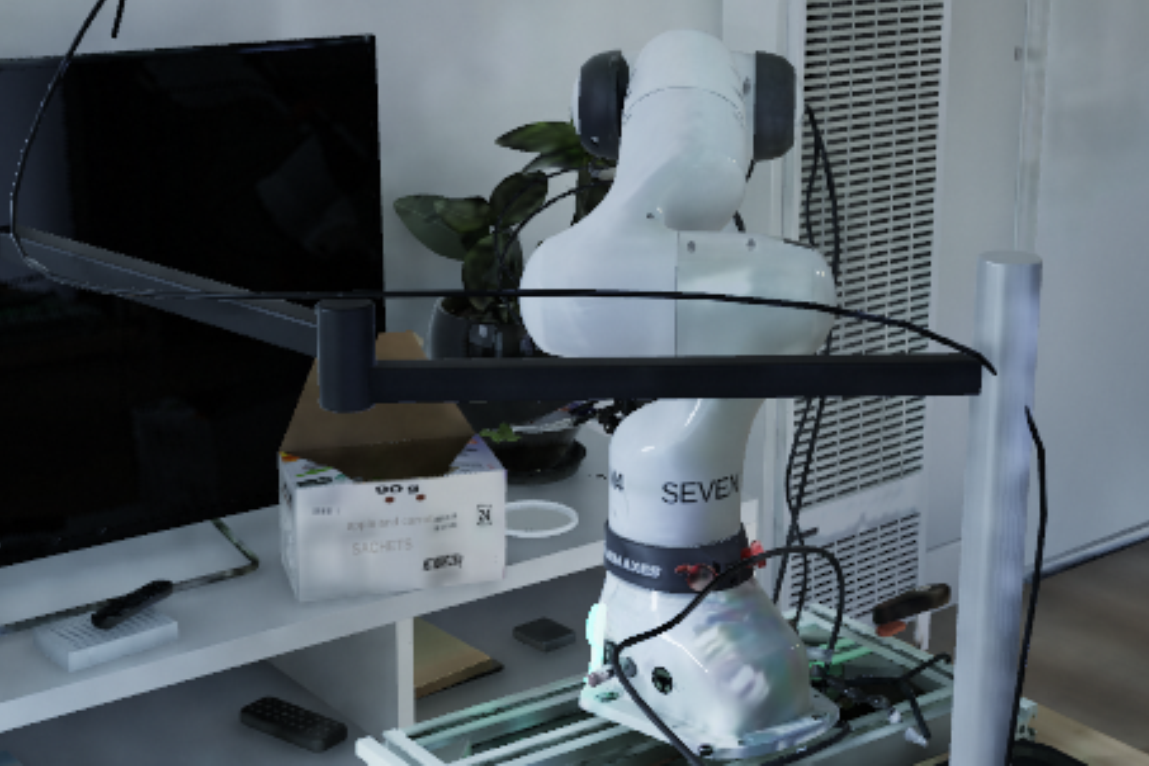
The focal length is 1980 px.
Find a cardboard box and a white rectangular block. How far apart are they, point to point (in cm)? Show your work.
Cardboard box: pixel (336, 556), depth ≈ 226.5 cm
White rectangular block: pixel (72, 648), depth ≈ 208.7 cm
Offset across the image ≈ 26.5 cm
Depth offset = 226.5 - 208.7 = 17.8 cm
Distance = √(offset across the image² + depth offset²) = √(26.5² + 17.8²) = 31.9 cm
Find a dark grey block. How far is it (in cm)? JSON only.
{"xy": [544, 635], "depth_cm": 263.0}
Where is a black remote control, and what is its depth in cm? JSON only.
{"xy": [100, 617], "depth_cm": 212.8}
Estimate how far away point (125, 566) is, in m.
2.37
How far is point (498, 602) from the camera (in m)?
2.78
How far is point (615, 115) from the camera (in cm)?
181.9
